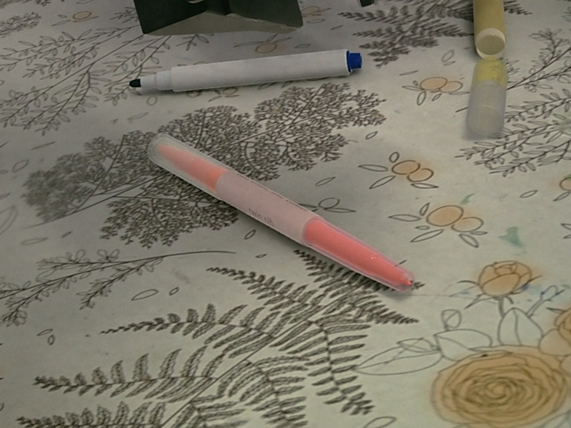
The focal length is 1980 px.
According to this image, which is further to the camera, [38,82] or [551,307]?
[38,82]

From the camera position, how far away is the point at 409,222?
640 mm

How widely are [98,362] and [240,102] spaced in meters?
0.17

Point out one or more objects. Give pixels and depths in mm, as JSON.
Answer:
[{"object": "pink cylinder", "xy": [203, 166], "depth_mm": 671}, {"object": "yellow cylinder", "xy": [484, 78], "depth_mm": 691}, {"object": "white pen", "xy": [217, 73], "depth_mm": 741}]

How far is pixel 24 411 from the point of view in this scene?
581 millimetres

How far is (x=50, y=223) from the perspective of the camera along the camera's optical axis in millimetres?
676

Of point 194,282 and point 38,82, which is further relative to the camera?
point 38,82

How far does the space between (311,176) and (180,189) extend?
0.05 m

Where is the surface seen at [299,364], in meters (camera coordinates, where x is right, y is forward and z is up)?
(0.004, 0.580, -0.044)

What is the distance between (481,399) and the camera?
55.1 cm

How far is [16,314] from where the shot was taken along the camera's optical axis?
2.060 feet

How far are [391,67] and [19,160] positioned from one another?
142mm

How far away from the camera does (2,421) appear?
57.8 centimetres

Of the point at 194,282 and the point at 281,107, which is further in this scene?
the point at 281,107

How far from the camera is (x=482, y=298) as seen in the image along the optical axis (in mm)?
595

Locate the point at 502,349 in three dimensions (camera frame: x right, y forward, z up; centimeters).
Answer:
(6.3, 57.1, -3.9)

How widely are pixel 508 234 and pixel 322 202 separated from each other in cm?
6.9

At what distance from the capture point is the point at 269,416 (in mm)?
559
